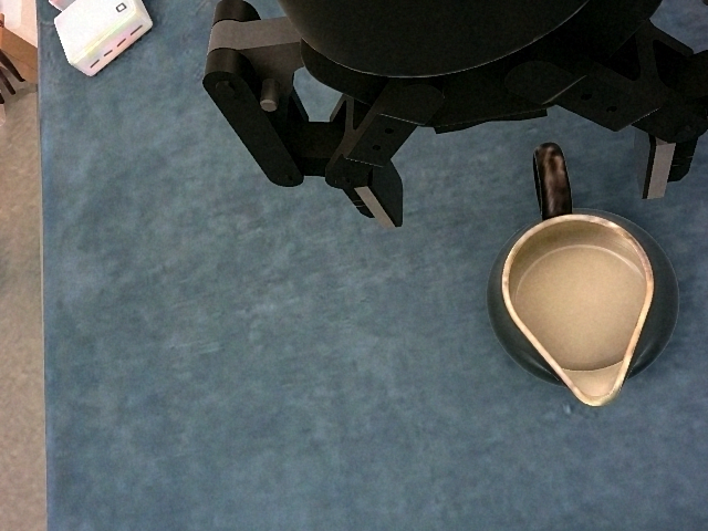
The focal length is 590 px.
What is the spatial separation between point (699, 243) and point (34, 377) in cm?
150.6

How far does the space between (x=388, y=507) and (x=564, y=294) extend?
0.154m

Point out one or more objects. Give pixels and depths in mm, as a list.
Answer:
- small white box (99, 43): 470 mm
- black pitcher (585, 335): 313 mm

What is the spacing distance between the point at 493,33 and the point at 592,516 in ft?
0.902

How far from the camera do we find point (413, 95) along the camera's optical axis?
0.143 metres

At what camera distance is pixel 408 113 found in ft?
0.490

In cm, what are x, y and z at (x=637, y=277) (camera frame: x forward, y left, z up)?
(30.9, -14.7, -0.6)

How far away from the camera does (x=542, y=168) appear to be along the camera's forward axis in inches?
10.65

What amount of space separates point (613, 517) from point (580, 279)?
120 millimetres

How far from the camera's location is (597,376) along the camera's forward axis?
0.838 ft

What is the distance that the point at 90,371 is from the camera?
434 mm

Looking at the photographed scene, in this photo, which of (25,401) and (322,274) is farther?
(25,401)

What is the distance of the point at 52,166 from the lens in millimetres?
492

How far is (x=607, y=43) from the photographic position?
0.445 feet

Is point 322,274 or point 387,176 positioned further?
point 322,274

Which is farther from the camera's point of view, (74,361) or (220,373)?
(74,361)

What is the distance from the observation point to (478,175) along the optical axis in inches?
14.02

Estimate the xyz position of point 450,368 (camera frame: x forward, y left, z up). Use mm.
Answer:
(339, -55, -59)
